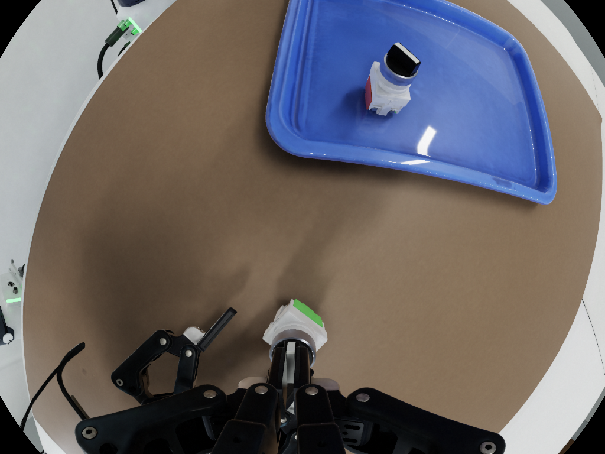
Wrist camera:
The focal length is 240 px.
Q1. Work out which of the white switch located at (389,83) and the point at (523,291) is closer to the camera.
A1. The white switch located at (389,83)

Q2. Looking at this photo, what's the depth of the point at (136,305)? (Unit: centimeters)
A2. 19.7 centimeters

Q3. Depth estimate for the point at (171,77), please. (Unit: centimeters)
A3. 19.8 centimeters

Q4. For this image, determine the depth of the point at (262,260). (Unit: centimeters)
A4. 19.6 centimeters

